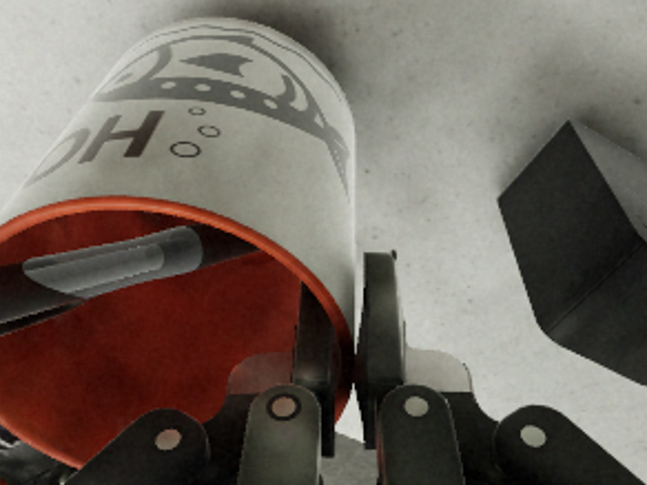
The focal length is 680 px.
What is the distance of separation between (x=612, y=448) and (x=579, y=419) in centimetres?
3.1

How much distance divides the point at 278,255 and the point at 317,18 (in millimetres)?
119

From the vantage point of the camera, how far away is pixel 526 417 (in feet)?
0.372

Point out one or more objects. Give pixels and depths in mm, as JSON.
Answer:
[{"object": "pen", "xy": [65, 277], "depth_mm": 136}]

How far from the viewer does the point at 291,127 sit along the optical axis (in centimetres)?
15.7

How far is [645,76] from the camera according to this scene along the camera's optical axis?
0.735 ft

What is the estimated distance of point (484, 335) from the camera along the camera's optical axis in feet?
0.992

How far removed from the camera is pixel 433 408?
11.5 cm

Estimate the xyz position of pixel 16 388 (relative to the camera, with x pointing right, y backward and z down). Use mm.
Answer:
(-69, -159, 32)

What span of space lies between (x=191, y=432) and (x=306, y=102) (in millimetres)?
91

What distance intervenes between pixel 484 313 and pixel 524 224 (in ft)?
0.254

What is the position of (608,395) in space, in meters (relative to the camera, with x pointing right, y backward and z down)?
(0.136, -0.325, 0.072)

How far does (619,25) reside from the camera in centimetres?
21.3

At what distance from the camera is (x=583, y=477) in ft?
0.343

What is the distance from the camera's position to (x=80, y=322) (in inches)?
7.23
